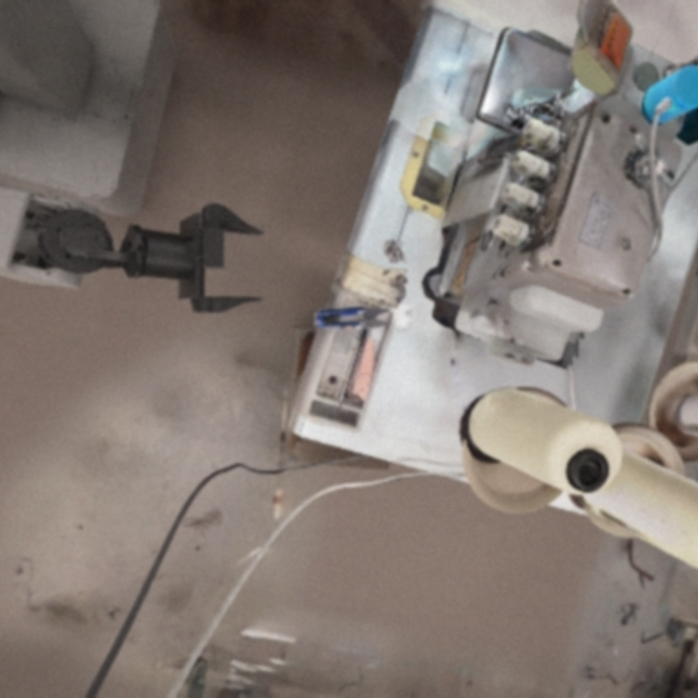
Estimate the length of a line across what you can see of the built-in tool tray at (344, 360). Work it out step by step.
Real span ≈ 18.8 cm
Edges: (323, 425), (366, 296)
Apparent span = √((366 - 323)² + (425 - 296)²) = 136 px
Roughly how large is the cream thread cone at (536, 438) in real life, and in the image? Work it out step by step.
Real span ≈ 14.4 cm
Edges: (463, 413), (619, 468)
Apparent span = √((619 - 463)² + (468 - 413)²) = 165 px
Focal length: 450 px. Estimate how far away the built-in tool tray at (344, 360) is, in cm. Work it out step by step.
Distance = focal length · real span / apparent span = 450 · 18.8 / 136 = 62.2 cm
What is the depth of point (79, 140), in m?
0.995
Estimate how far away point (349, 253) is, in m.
0.615
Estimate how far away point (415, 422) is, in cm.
64.5
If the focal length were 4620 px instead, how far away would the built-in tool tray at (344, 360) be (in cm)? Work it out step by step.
Distance = focal length · real span / apparent span = 4620 · 18.8 / 136 = 638.6 cm
